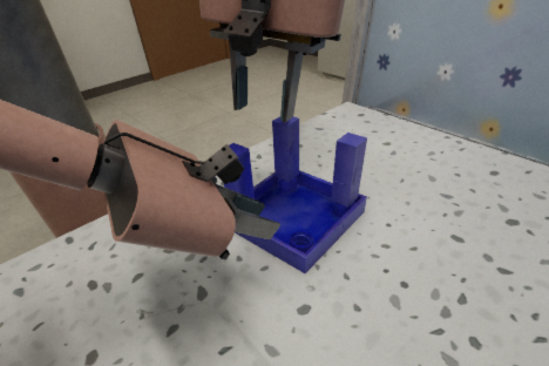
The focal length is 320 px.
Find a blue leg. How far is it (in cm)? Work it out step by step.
Location: (348, 183)
Opposite edges: (341, 203), (352, 133)
Size in pixels = √((352 - 341)² + (203 - 133)²) = 71 px
True size ≈ 10.3 cm
Depth = focal length × true size / size in pixels = 320 × 10.3 / 71 = 46.4 cm
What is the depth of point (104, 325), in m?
0.397
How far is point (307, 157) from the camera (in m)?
0.659
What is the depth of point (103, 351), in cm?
37.2
